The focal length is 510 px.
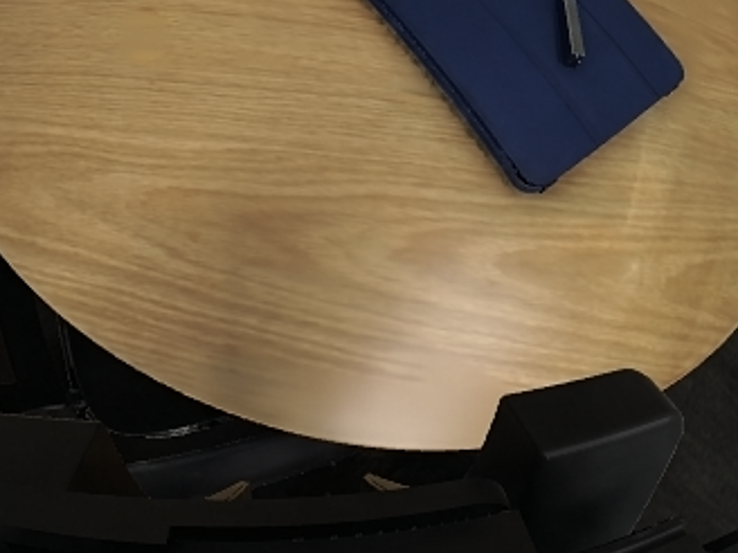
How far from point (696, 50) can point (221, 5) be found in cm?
40.2

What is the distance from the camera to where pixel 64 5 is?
0.292 meters

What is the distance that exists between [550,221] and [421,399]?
0.434ft

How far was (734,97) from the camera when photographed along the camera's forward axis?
1.179ft

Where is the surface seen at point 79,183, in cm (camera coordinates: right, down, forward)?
(-17.4, -5.3, 27.1)

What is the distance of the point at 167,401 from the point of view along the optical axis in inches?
19.52

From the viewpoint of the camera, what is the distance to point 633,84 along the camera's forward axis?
321mm

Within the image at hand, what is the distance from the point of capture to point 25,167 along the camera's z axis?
0.267m

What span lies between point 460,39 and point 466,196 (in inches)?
4.15

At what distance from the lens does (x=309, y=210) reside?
288mm

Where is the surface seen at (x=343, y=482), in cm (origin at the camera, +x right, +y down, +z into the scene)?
(-3.5, 39.9, 94.6)

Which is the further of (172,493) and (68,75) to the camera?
(172,493)

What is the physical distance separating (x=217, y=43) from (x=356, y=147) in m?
0.118

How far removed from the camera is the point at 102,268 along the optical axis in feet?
0.867

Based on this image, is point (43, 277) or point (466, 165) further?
point (466, 165)

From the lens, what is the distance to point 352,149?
299 mm

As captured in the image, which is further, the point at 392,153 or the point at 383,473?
the point at 383,473
